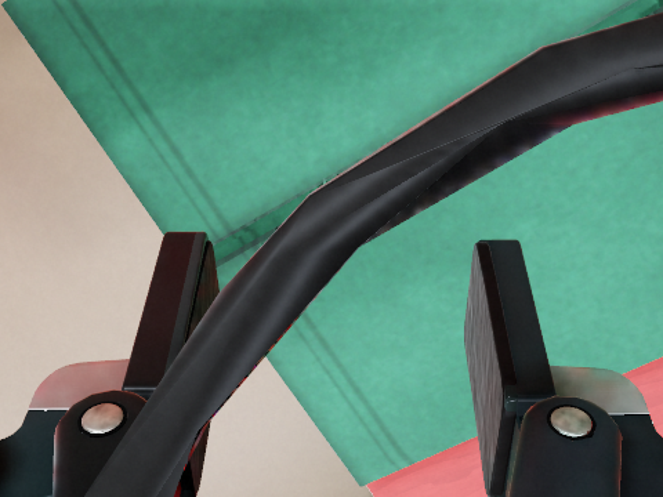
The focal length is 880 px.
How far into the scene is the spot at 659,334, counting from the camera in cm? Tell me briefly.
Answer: The spot at 659,334 sits about 23.4 cm away.
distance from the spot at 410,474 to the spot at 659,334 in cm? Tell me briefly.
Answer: Best guess: 9.0 cm.
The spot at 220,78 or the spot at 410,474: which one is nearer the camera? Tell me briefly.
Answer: That's the spot at 220,78.
